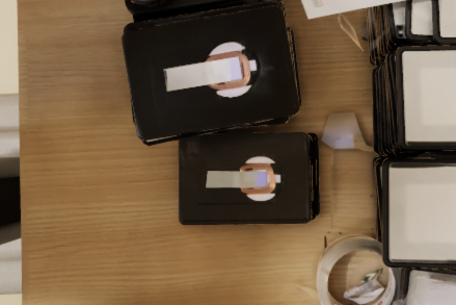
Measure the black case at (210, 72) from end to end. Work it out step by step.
True span ≈ 15.1 cm
Edge pixels: (128, 87), (291, 59)
Span in the image = sqrt((291 - 128)^2 + (87 - 59)^2) = 165 px
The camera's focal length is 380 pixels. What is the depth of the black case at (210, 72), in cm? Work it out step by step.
Depth = focal length * true span / span in the image = 380 * 15.1 / 165 = 34.8 cm
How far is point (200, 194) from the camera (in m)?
0.439
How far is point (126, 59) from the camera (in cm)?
35.1
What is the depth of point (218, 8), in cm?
37.0
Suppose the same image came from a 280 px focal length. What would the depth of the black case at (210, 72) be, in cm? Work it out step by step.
Depth = focal length * true span / span in the image = 280 * 15.1 / 165 = 25.6 cm
